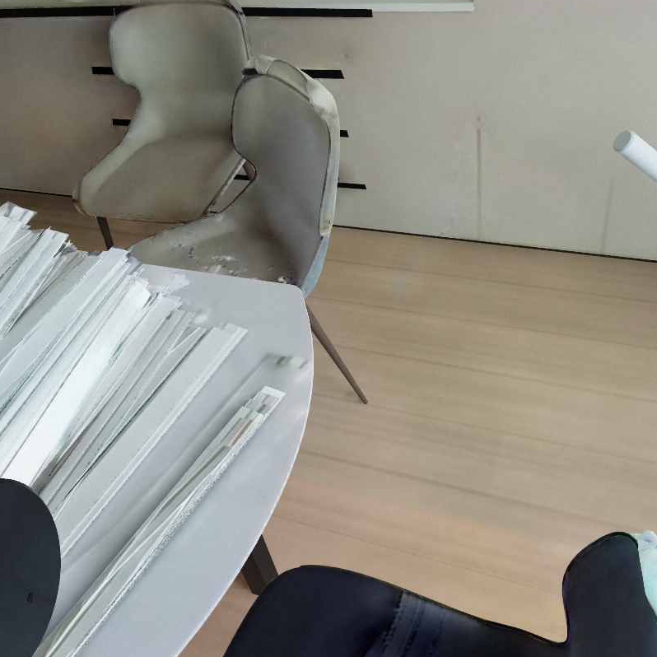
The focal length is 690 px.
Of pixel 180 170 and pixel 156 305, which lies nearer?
pixel 156 305

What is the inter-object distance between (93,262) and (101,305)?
3.40 inches

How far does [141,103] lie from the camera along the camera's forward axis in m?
2.207

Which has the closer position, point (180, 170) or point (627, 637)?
point (627, 637)

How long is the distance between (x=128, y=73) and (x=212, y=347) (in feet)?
4.868

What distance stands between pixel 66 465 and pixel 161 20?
161.2 cm

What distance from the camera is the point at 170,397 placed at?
3.091ft

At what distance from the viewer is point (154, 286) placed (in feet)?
3.634

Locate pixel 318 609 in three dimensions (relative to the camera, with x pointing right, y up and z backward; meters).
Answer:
(-0.015, -0.411, -0.988)

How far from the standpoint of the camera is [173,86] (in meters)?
2.151

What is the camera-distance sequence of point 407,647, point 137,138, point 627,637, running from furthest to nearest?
point 137,138 → point 407,647 → point 627,637

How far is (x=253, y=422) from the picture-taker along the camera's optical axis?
34.79 inches

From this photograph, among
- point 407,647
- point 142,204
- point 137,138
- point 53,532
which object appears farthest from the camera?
point 137,138

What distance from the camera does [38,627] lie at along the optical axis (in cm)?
32.9

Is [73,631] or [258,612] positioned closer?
[73,631]

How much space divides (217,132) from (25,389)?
4.708ft

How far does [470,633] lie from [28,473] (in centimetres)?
61.9

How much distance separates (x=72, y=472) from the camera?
856mm

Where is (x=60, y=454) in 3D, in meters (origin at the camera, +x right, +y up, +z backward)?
(-0.346, -0.163, -0.887)

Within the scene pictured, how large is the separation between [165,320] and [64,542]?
0.369m

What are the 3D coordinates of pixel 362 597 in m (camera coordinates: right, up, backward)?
(0.050, -0.393, -0.988)

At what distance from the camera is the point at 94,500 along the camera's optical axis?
2.735ft

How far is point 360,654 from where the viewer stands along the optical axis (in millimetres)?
930
